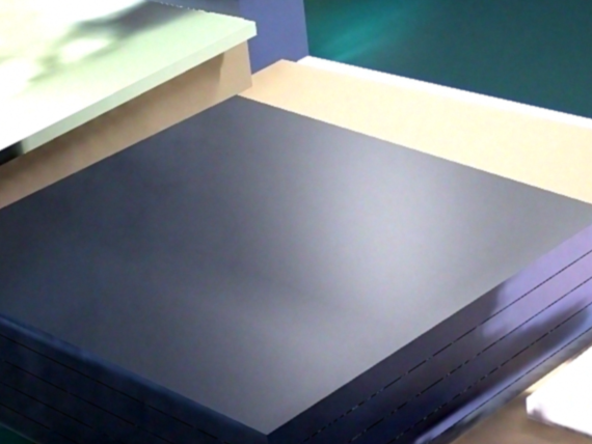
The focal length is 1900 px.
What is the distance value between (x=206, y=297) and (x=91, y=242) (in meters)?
0.122

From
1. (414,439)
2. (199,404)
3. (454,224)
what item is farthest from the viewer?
(454,224)

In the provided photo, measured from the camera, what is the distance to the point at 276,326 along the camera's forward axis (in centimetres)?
118.0

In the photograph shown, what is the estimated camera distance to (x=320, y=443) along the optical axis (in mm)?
1111

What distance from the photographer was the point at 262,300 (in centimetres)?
121.1

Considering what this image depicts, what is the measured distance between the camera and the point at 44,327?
3.950 ft

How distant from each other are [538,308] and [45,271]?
1.078 feet

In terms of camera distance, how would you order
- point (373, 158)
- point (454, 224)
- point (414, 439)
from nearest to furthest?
point (414, 439)
point (454, 224)
point (373, 158)

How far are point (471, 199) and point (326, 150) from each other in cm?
13.9

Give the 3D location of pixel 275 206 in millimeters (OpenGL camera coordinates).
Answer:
(-14, 11, -1328)

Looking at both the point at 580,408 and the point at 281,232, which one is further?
the point at 281,232

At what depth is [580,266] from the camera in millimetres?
1268

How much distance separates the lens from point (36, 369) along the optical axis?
4.019 ft

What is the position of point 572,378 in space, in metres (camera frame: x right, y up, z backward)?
(0.180, -0.102, -1.237)

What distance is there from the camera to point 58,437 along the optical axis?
1239 mm

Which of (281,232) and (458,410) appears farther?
(281,232)

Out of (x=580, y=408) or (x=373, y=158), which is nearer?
(x=580, y=408)

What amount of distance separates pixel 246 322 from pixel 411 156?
25.1cm

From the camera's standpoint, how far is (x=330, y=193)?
1.339 m

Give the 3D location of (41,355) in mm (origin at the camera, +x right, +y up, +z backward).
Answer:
(-163, -85, -1214)

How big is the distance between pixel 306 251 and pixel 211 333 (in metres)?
0.116

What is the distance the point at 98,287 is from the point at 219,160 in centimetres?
19.7

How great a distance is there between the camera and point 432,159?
1374 mm
